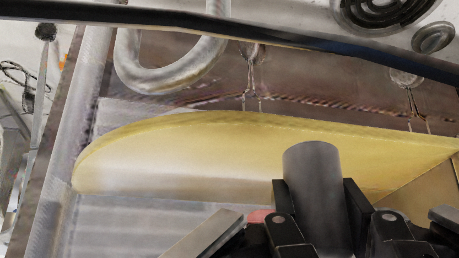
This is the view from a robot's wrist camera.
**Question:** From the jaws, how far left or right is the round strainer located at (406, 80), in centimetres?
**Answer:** Roughly 15.7 centimetres right.

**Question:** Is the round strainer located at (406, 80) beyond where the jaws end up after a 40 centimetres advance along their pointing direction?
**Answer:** No.

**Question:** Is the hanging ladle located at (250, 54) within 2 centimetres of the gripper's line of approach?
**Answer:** No.

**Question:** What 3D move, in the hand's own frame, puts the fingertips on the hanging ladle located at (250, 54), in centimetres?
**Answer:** Measured from the fingertips in the gripper frame, the hanging ladle located at (250, 54) lies 2.9 centimetres left, 4.7 centimetres up and 23.1 centimetres forward.

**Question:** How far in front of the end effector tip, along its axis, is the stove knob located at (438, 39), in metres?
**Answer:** 0.325 metres along the approach axis.

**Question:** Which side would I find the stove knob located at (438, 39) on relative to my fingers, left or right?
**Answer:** Going by the photo, right.

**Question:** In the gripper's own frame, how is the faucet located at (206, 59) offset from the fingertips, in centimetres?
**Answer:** It's 6.0 centimetres left, 5.3 centimetres up and 10.3 centimetres forward.

